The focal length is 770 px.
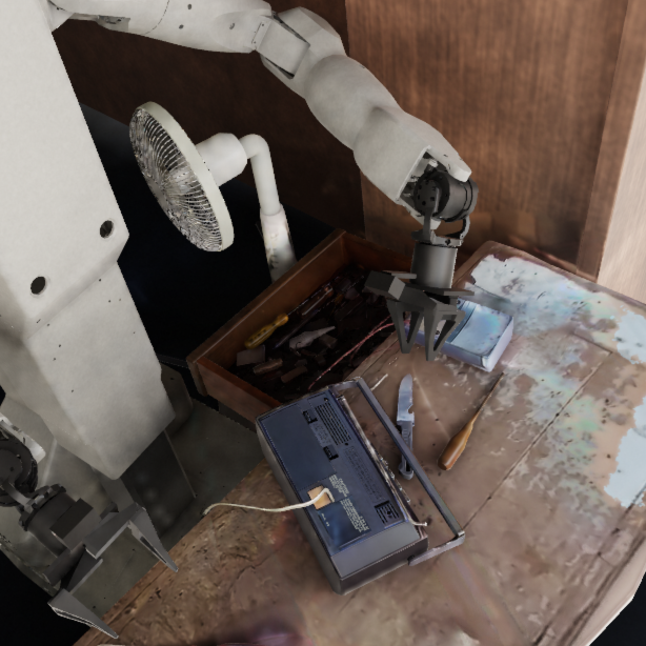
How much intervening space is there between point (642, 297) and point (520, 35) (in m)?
0.733

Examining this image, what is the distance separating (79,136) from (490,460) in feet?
2.221

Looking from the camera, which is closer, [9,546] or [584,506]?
[584,506]

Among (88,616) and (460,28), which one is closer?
(88,616)

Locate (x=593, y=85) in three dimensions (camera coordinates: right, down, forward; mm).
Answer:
(377, -330, 1073)

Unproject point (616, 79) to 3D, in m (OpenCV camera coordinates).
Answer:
(0.392, -0.326, 1.031)

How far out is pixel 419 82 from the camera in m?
1.289

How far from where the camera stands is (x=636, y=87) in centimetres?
102.0

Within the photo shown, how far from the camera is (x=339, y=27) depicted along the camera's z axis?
1.951 m

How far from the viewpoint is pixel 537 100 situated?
1152 mm

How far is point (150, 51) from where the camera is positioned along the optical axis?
261.9cm

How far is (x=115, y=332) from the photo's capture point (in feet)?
3.929

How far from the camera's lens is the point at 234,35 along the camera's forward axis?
118.6 centimetres

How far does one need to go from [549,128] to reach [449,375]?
0.404m

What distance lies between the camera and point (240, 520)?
3.373ft

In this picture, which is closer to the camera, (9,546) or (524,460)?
(524,460)

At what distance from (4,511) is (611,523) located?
1129 mm
